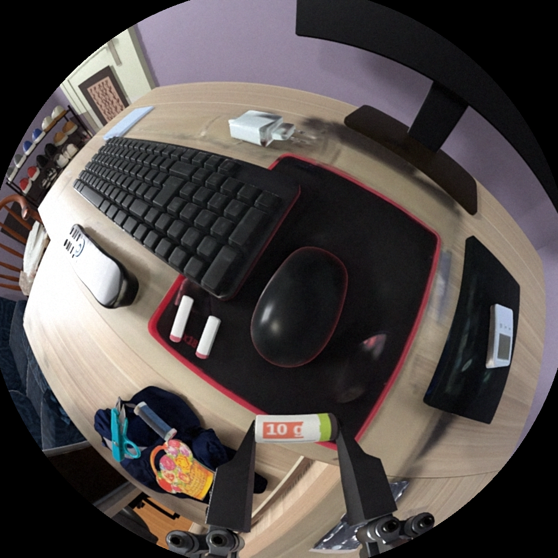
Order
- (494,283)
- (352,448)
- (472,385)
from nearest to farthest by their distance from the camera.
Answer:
1. (352,448)
2. (472,385)
3. (494,283)

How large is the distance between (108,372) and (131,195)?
264 millimetres

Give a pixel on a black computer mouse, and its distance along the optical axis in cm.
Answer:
(281, 330), 12.1 cm

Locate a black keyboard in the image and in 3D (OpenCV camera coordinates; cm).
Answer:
(216, 225), at (-5.0, -4.3, 15.3)

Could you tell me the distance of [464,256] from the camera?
17.3cm

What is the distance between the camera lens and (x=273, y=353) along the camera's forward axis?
125 mm

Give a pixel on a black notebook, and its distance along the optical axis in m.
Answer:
[462, 387], 0.121 m

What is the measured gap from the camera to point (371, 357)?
0.146 m

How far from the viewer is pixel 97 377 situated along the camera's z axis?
208 mm

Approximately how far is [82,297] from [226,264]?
13.42 inches

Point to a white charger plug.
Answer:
[252, 133]

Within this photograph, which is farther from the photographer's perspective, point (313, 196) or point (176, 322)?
point (313, 196)

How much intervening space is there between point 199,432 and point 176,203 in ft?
0.826

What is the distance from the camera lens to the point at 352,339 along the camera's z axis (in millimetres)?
151

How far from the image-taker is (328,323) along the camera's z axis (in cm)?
12.7

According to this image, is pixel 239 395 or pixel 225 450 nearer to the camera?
pixel 239 395

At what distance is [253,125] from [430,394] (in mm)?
340

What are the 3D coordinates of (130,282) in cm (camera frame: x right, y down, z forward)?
(-13.7, 0.3, 15.1)

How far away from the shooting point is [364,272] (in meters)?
0.166

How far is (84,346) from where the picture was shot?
8.67 inches

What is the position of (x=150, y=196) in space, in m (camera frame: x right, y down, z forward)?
(-0.131, -0.083, 0.165)

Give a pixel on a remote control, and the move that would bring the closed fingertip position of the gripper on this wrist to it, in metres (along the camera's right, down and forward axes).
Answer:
[106,274], offset (-0.173, -0.077, 0.057)

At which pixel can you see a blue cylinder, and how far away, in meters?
(169, 432), 0.163 meters
